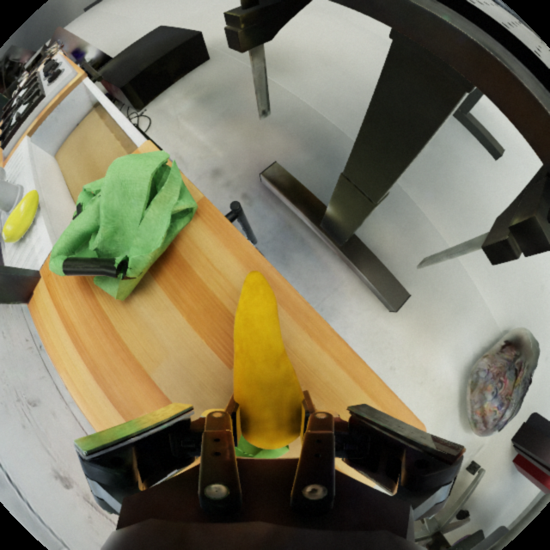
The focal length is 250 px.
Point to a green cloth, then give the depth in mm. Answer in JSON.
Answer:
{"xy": [119, 247], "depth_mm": 161}

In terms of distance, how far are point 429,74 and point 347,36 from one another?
1.46 meters

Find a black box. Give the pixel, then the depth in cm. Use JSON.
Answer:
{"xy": [159, 70], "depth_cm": 75.9}

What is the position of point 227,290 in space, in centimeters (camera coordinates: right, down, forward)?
(-3.5, 1.2, 17.9)

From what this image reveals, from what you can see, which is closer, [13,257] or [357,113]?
[13,257]

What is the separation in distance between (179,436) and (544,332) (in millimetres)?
1514

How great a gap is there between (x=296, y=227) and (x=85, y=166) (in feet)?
2.00

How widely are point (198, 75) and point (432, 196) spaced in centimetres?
119.8

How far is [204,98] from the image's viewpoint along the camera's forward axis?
862 mm

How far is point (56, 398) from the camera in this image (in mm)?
154

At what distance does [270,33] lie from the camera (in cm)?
14.6

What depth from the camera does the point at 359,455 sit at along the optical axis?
8.7cm

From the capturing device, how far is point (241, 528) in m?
0.02

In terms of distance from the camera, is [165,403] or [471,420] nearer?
[165,403]

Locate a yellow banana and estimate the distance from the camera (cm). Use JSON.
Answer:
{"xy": [24, 210], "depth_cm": 17.7}

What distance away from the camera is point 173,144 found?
83.6 cm

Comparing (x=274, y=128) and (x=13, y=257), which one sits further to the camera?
(x=274, y=128)

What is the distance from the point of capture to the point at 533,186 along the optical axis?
8.7 centimetres

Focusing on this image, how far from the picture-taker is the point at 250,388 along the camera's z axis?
119 mm

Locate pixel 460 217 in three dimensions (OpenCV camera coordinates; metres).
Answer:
(0.722, -0.223, 0.749)
